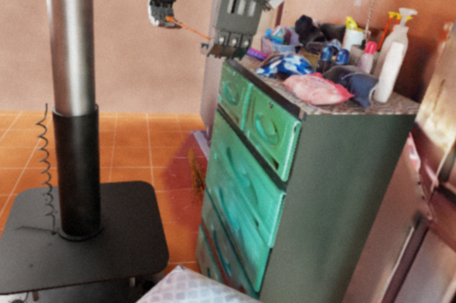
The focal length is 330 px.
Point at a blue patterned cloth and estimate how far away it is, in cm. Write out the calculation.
Location: (275, 71)
Opposite edges: (259, 65), (311, 65)
Size in pixels = 311 − 259 = 52 px
True size ≈ 16.0 cm
Depth = focal length × true size / size in pixels = 330 × 16.0 / 52 = 101.5 cm
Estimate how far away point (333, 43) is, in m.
1.151
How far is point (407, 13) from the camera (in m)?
0.866
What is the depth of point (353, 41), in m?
1.048
